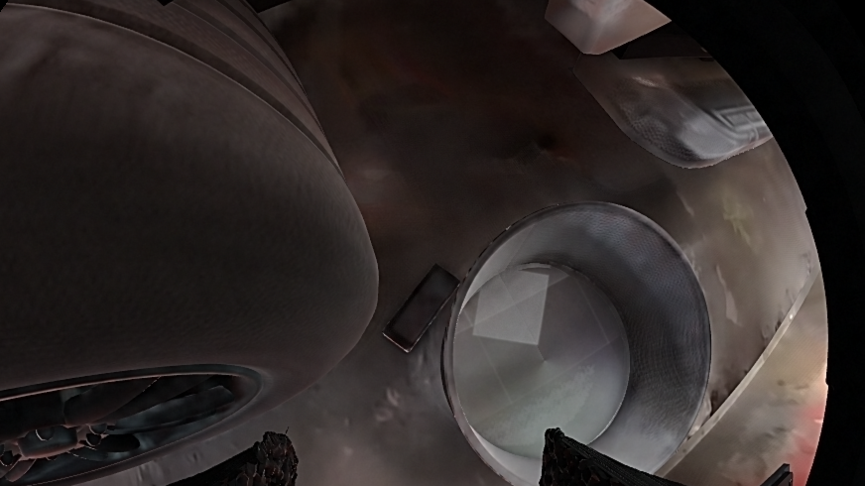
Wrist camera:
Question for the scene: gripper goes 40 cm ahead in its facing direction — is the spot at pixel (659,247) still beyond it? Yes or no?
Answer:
No
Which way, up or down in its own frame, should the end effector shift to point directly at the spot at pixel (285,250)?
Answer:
To aim directly at the spot at pixel (285,250), the end effector must shift, in its own frame, up.
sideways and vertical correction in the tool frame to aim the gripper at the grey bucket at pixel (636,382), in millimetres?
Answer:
In the gripper's frame, pointing the fingers straight at the grey bucket at pixel (636,382) calls for a shift of 298 mm right and 162 mm down.
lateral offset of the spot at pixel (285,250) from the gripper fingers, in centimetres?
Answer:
My estimate is 5.0 cm left.
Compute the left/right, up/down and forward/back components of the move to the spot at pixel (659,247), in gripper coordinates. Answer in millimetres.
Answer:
In the gripper frame, the offset from the fingertips to the spot at pixel (659,247) is 276 mm right, 24 mm up and 254 mm forward.
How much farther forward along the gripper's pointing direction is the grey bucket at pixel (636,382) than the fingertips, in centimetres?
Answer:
I'd say 27.0 cm.
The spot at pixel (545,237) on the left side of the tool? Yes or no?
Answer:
No
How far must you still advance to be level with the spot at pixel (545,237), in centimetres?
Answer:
It's 30.6 cm.
